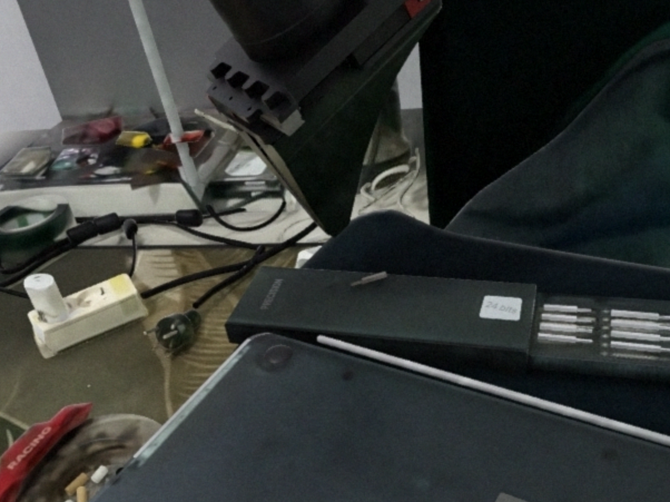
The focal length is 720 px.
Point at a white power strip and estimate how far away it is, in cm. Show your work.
Position in the image: (89, 321)
Edges: (38, 336), (138, 294)
Apparent size = √((138 - 38)² + (336 - 294)²) = 108 px
Actual size ≈ 12.1 cm
Distance from the camera = focal length · actual size / apparent size = 720 · 12.1 / 108 = 80.7 cm
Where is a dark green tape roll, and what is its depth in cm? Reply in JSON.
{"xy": [27, 223], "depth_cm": 103.2}
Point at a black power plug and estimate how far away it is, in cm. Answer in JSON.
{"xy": [179, 331], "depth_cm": 72.1}
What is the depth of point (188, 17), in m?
1.06
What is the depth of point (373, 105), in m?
0.34
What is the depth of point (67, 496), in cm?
59.2
